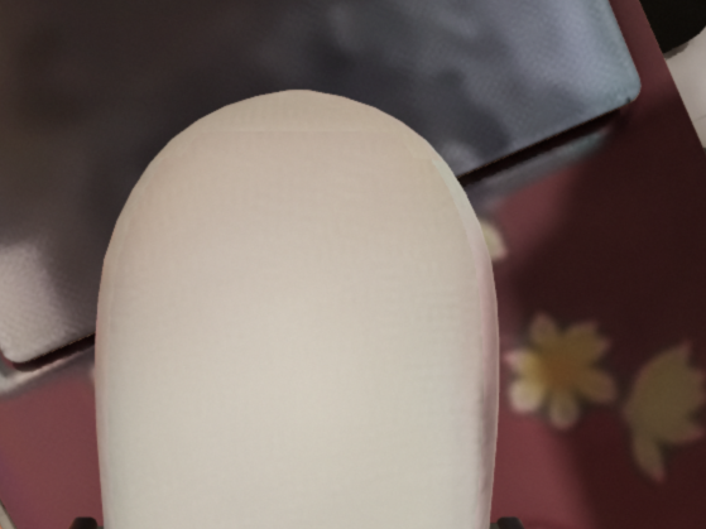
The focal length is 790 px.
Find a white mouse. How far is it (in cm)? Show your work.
Position in the image: (339, 452)
Edge pixels: (95, 387), (498, 387)
Span in the image = 498 - 95 = 403 px
Actual span ≈ 5.8 cm
Distance from the camera = focal length * actual span / span in the image = 790 * 5.8 / 403 = 11.4 cm
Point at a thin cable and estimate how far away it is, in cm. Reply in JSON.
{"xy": [4, 514], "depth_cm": 21.3}
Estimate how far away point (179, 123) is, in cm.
20.0
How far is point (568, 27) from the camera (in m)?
0.199
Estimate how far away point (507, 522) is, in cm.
12.9
